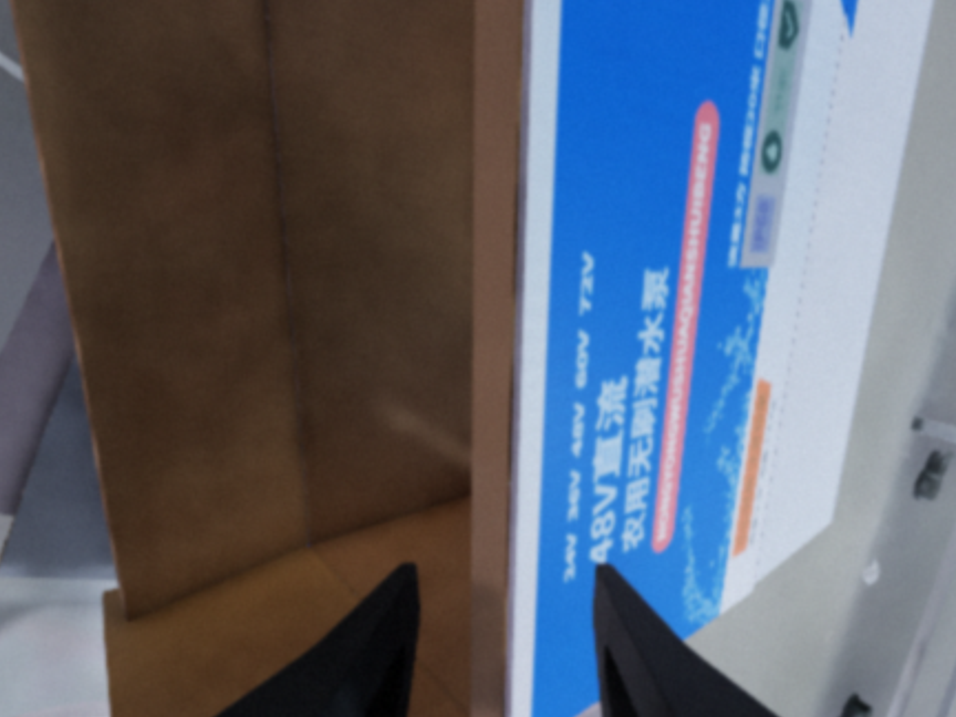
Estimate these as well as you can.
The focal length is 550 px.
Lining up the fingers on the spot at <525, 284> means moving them 0.5 centimetres right and 4.6 centimetres up.
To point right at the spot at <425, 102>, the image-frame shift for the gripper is up.
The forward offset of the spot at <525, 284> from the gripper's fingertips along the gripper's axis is 7.1 centimetres.
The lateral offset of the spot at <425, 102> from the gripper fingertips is 5.8 centimetres left.
